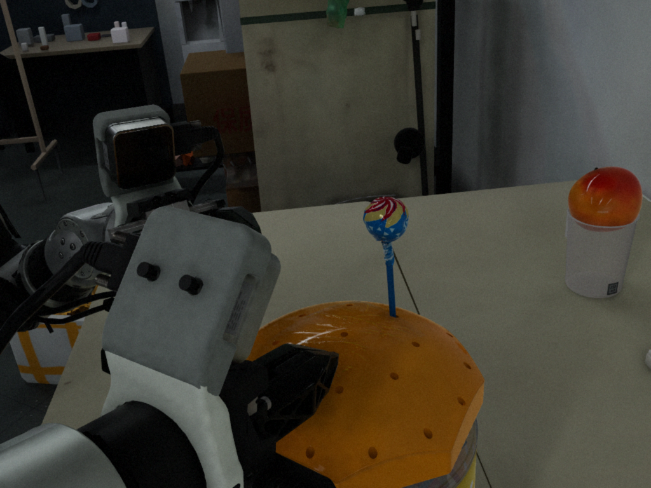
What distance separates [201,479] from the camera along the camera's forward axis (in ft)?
0.740

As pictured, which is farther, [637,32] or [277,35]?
[277,35]

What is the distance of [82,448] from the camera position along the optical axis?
199mm

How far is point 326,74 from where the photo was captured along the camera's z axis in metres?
1.374

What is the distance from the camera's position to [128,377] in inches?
9.19

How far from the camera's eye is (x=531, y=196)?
1.053 meters

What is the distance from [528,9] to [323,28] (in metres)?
0.458

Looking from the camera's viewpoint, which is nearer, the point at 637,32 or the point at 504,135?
the point at 637,32

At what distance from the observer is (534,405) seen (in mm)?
628

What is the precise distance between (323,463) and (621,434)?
0.382 metres

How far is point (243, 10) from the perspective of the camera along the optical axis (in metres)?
1.302

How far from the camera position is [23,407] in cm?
192.0

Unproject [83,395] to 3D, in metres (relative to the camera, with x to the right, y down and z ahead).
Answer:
(-0.249, 0.156, 0.685)

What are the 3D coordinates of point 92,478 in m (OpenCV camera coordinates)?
(-0.067, 0.068, 0.193)

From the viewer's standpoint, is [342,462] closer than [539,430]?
Yes

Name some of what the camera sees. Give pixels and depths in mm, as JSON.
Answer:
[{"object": "translucent drinking vessel", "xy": [600, 277], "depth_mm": 764}, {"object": "red-orange fruit", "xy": [617, 201], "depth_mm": 719}, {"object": "blue lollipop", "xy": [384, 219], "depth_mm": 343}]

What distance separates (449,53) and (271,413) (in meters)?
1.645

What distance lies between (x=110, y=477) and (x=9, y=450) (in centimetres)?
3.0
